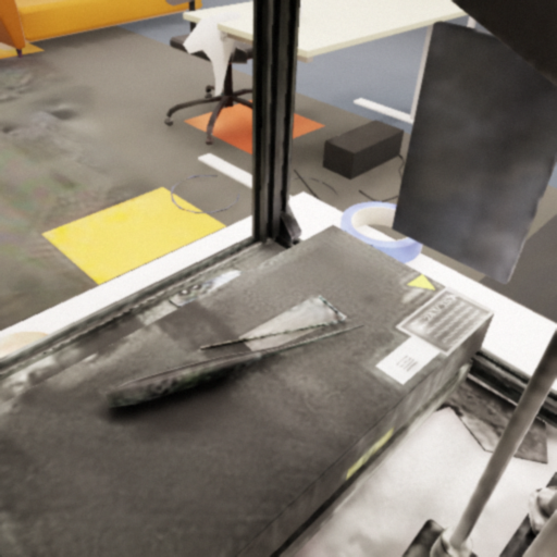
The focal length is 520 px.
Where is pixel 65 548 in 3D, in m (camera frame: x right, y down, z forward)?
(-0.115, 0.146, 0.284)

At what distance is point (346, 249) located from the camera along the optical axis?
51.5cm

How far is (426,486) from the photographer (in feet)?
1.325

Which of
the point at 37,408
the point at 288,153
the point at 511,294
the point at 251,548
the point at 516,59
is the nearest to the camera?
the point at 516,59

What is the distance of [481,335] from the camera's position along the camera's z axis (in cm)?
45.4

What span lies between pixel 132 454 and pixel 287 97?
14.14 inches

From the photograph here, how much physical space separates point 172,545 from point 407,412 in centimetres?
19.8

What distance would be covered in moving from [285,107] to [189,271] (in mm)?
194

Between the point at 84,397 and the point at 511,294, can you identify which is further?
the point at 511,294

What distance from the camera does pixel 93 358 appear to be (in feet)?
1.284

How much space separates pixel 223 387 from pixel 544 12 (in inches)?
12.75

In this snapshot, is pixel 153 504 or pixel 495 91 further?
pixel 153 504

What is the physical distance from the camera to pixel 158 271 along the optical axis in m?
0.601

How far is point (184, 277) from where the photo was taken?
0.548 meters

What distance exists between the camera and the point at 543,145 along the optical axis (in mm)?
153

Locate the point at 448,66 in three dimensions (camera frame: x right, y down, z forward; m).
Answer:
(0.053, -0.066, 0.163)

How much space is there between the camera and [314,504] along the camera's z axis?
0.343 metres

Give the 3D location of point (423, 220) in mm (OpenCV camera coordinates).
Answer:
(54, -21, 194)

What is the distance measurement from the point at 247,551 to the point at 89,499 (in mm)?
96

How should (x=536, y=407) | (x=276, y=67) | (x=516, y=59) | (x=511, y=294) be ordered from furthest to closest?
(x=511, y=294)
(x=276, y=67)
(x=536, y=407)
(x=516, y=59)

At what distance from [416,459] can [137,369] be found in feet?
0.758

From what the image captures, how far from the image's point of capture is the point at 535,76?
14.7 cm
